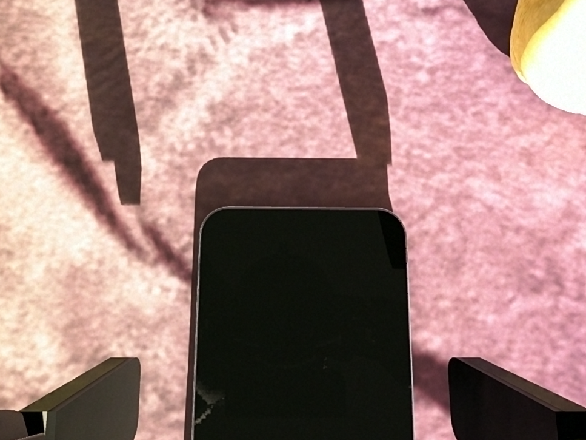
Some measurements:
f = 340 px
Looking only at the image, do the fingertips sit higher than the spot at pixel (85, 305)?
No.

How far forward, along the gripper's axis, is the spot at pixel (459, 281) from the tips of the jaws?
Around 20 mm to go.

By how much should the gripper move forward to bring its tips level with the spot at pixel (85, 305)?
That'd be 20 mm.

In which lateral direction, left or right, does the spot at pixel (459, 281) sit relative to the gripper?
Right!

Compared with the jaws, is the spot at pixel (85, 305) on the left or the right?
Confirmed: left.

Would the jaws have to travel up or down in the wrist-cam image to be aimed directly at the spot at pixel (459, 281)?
Nudge it up.

